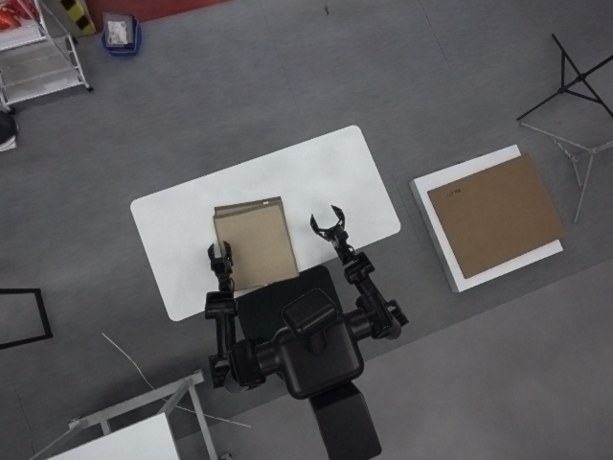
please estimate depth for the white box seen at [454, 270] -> ~2.51 m
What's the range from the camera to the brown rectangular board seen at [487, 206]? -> ~2.60 m
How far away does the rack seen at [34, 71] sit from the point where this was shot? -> ~2.43 m
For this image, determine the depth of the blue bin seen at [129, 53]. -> ~2.55 m
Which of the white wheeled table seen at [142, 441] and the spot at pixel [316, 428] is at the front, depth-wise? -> the white wheeled table seen at [142, 441]
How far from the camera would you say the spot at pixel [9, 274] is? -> ~2.30 m
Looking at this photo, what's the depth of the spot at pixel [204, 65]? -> ~2.65 m
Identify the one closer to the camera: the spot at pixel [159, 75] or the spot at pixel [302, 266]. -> the spot at pixel [302, 266]
